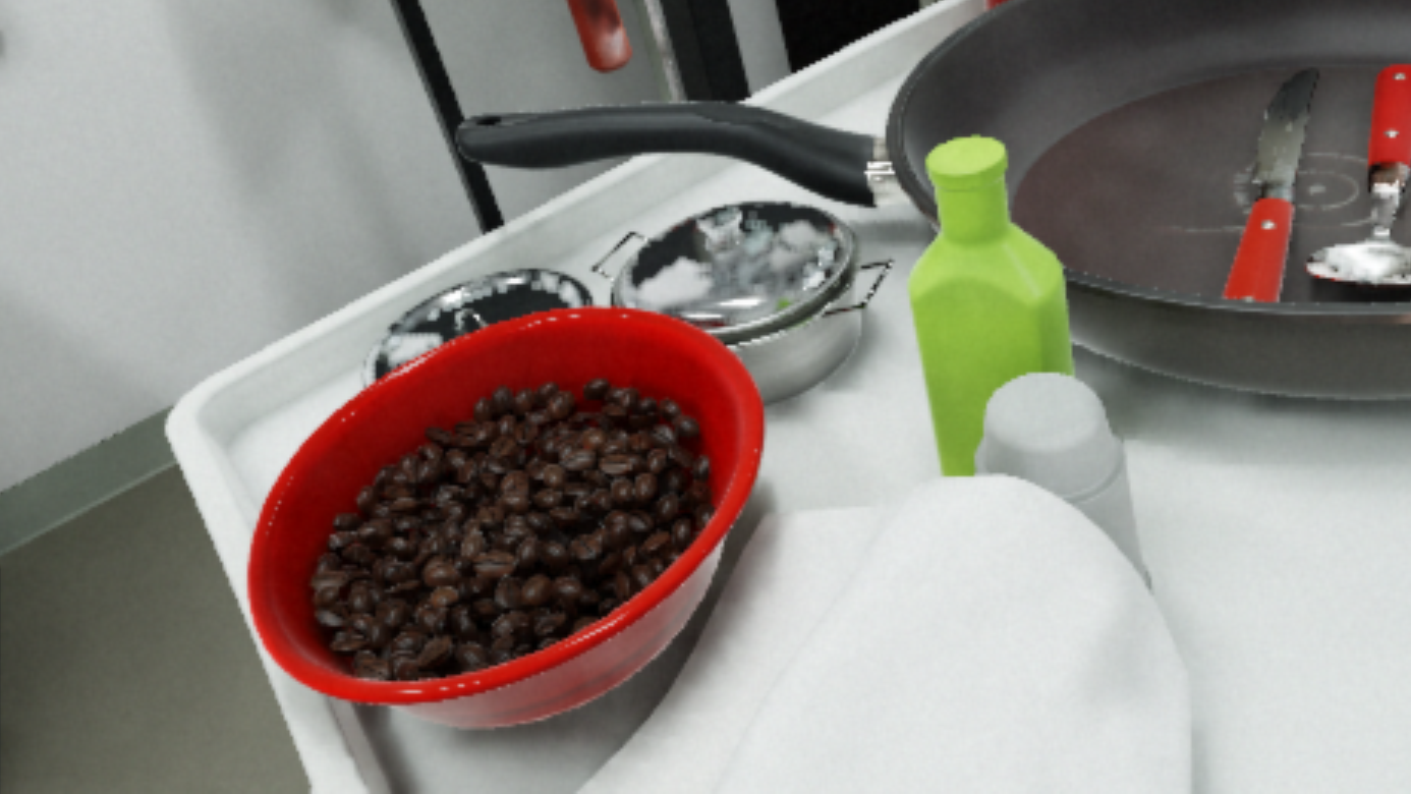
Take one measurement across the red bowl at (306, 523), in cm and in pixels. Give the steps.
Physical size ≈ 15.4 cm
Edges: (265, 647), (760, 400)
Size in the image = √((760 - 265)² + (647 - 400)²) = 553 px
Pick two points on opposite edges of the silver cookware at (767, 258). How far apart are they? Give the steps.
Physical size ≈ 9.4 cm
Edges: (614, 297), (851, 238)
Size in the image = √((851 - 614)² + (297 - 238)²) = 244 px
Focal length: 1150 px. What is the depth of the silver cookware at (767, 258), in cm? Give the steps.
Depth = focal length × physical size / size in the image = 1150 × 9.4 / 244 = 44.3 cm
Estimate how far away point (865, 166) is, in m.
0.474
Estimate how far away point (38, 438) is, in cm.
174.8
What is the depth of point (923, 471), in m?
0.380
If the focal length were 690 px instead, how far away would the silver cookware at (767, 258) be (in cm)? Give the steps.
Depth = focal length × physical size / size in the image = 690 × 9.4 / 244 = 26.6 cm
